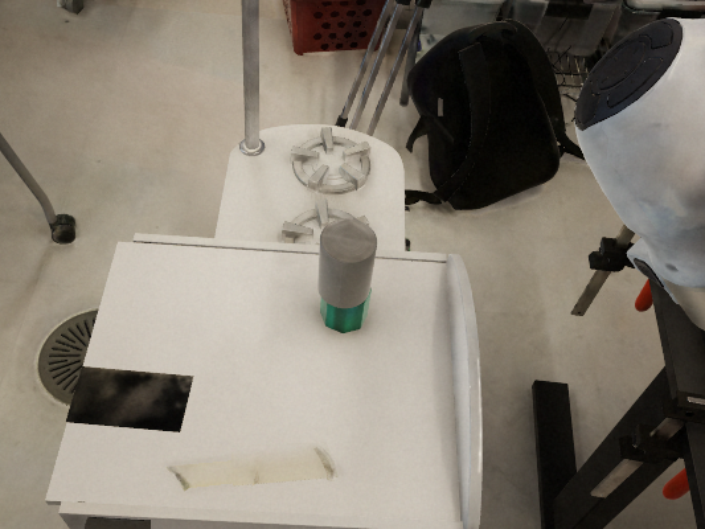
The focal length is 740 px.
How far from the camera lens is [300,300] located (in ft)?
2.120

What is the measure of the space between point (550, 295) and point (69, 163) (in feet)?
3.961

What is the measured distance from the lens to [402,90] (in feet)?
6.611

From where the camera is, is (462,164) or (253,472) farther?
(462,164)

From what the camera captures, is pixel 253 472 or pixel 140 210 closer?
pixel 253 472

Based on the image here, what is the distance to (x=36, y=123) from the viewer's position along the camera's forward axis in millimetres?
1913

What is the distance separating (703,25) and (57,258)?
1.539 meters

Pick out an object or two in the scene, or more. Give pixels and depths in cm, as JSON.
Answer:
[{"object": "white panel", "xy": [463, 352], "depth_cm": 58.0}, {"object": "grey cylinder", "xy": [337, 284], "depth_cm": 56.9}]

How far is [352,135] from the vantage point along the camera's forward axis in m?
1.324

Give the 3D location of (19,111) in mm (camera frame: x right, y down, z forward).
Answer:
(-867, -398, 1935)

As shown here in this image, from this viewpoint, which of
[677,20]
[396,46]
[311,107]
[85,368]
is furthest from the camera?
[396,46]

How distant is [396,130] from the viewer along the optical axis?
199.6cm

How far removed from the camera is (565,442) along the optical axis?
4.725 ft

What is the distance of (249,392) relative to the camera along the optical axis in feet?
1.936

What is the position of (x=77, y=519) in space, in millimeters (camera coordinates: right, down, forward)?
(-196, 182, 531)

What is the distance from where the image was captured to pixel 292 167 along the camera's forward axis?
1261 mm

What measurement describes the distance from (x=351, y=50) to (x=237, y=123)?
45.4cm

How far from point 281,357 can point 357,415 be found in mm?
81
